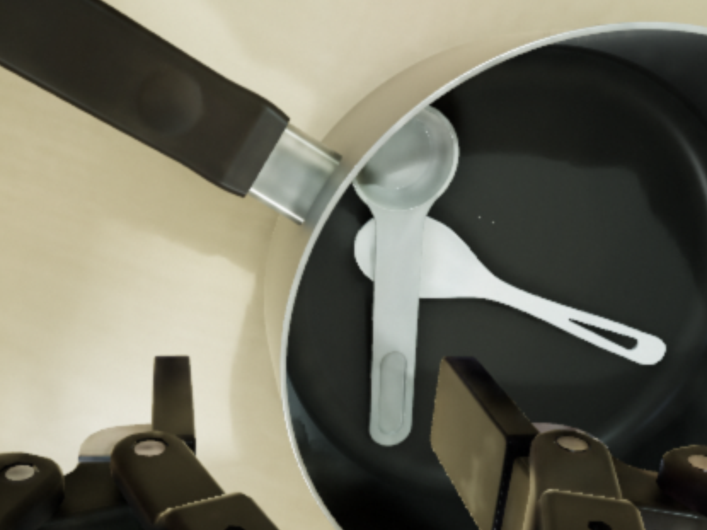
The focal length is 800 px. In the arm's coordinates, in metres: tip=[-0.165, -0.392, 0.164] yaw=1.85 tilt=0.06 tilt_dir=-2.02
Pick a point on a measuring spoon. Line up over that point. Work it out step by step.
Measuring spoon: at (404, 171)
Spot straight below the gripper: (262, 231)
Gap right in the picture ≈ 0.055 m
Gap up in the picture ≈ 0.026 m
Picture right, in the arm's axes = (cos(yaw), sin(yaw)) = (cos(1.85), sin(1.85)) = (-0.276, 0.961)
Picture up, in the arm's axes = (-sin(yaw), cos(yaw)) = (-0.961, -0.276)
Move = gap right × picture right + gap up × picture up = 0.055 × (-0.276, 0.961) + 0.026 × (-0.961, -0.276) = (-0.040, 0.046) m
Target = tip + move = (-0.165, -0.392) + (-0.040, 0.046) = (-0.205, -0.346) m
Distance to move = √((-0.040)² + 0.046²) = 0.061 m
Lined up to begin with (within 0.02 m)? 0.061 ≥ 0.02, so no
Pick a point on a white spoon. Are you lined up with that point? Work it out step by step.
White spoon: at (450, 266)
Spot straight below the gripper: (262, 231)
Gap right in the picture ≈ 0.078 m
Gap up in the picture ≈ -0.012 m
Picture right, in the arm's axes = (cos(yaw), sin(yaw)) = (cos(1.85), sin(1.85)) = (-0.276, 0.961)
Picture up, in the arm's axes = (-sin(yaw), cos(yaw)) = (-0.961, -0.276)
Move = gap right × picture right + gap up × picture up = 0.078 × (-0.276, 0.961) + (-0.012) × (-0.961, -0.276) = (-0.010, 0.078) m
Target = tip + move = (-0.165, -0.392) + (-0.010, 0.078) = (-0.175, -0.314) m
Distance to move = √((-0.010)² + 0.078²) = 0.079 m
Lined up (within 0.02 m)? 0.079 ≥ 0.02, so no
